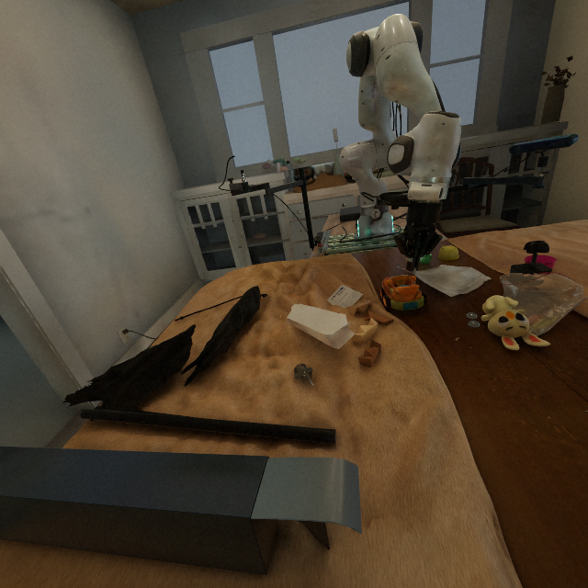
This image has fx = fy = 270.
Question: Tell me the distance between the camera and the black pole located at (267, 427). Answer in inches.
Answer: 14.8 inches

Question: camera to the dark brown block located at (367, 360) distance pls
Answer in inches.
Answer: 18.7 inches

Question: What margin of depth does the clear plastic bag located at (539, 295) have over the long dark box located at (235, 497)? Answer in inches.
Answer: 11.2 inches

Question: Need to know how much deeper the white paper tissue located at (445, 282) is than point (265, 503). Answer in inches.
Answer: 18.6 inches

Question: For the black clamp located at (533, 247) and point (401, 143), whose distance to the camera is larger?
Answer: point (401, 143)

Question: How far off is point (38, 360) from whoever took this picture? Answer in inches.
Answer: 58.2 inches

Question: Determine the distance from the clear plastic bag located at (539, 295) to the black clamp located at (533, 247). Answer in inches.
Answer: 3.9 inches

